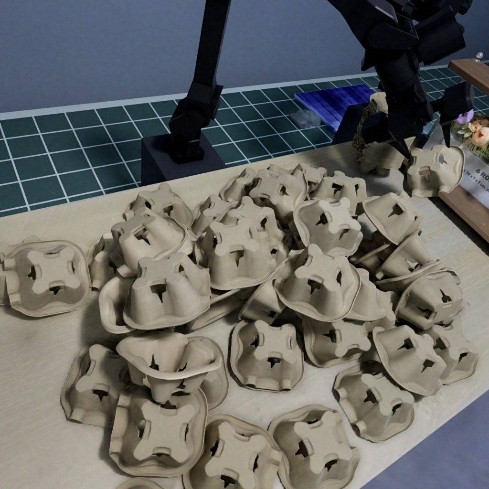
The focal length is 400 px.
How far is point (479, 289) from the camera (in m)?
0.783
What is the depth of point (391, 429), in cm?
57.0
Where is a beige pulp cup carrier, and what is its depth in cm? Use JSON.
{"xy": [448, 181], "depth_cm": 72.3}
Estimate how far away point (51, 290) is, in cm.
59.7
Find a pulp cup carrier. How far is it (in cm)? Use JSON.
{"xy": [128, 449], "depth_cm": 44.0}
